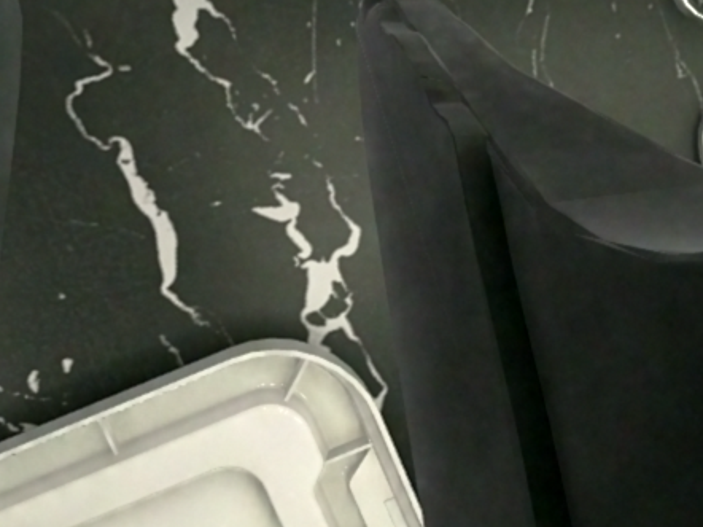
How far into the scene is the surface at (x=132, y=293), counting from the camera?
37.9 cm

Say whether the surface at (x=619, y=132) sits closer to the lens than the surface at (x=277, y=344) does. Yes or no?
yes

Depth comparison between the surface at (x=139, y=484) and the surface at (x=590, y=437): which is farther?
the surface at (x=139, y=484)

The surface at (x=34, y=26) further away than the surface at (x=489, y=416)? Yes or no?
yes

